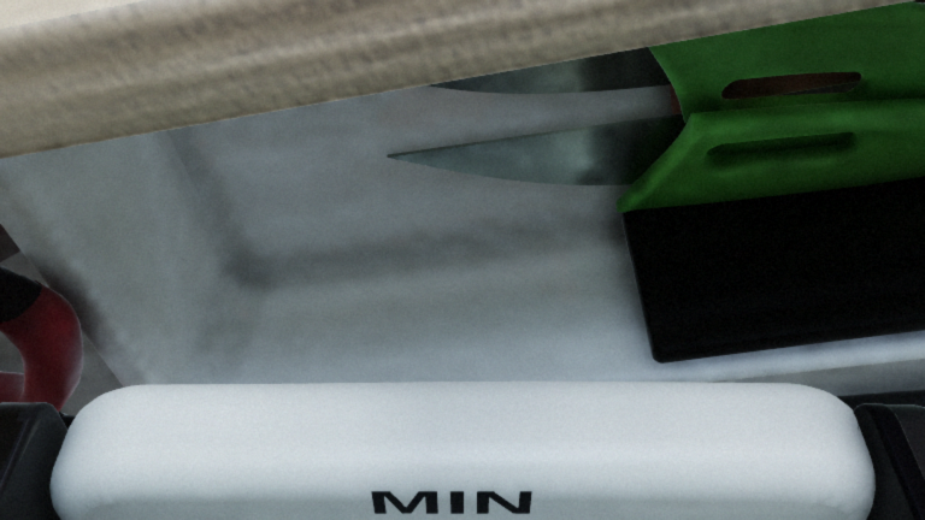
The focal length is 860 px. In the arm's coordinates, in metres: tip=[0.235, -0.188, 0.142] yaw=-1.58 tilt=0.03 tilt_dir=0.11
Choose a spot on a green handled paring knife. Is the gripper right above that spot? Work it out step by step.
Green handled paring knife: at (576, 159)
Spot straight below the gripper: (463, 37)
Error right in the image ≈ 0.023 m
Error up in the image ≈ -0.028 m
Image right, in the arm's axes = (cos(yaw), sin(yaw)) = (cos(-1.58), sin(-1.58)) = (-0.009, -1.000)
Image up, in the arm's axes = (-sin(yaw), cos(yaw)) = (1.000, -0.009)
Move = error right × image right + error up × image up = 0.023 × (-0.009, -1.000) + (-0.028) × (1.000, -0.009) = (-0.028, -0.023) m
New position = tip + move = (0.235, -0.188) + (-0.028, -0.023) = (0.207, -0.211) m
Length of the move = √((-0.028)² + (-0.023)²) = 0.036 m
Lined up (within 0.02 m)? 0.036 ≥ 0.02, so no
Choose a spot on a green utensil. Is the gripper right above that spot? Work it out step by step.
Green utensil: at (725, 161)
Spot straight below the gripper: (463, 37)
Error right in the image ≈ 0.052 m
Error up in the image ≈ -0.025 m
Image right, in the arm's axes = (cos(yaw), sin(yaw)) = (cos(-1.58), sin(-1.58)) = (-0.009, -1.000)
Image up, in the arm's axes = (-sin(yaw), cos(yaw)) = (1.000, -0.009)
Move = error right × image right + error up × image up = 0.052 × (-0.009, -1.000) + (-0.025) × (1.000, -0.009) = (-0.025, -0.052) m
New position = tip + move = (0.235, -0.188) + (-0.025, -0.052) = (0.210, -0.240) m
Length of the move = √((-0.025)² + (-0.052)²) = 0.058 m
Lined up (within 0.02 m)? 0.058 ≥ 0.02, so no
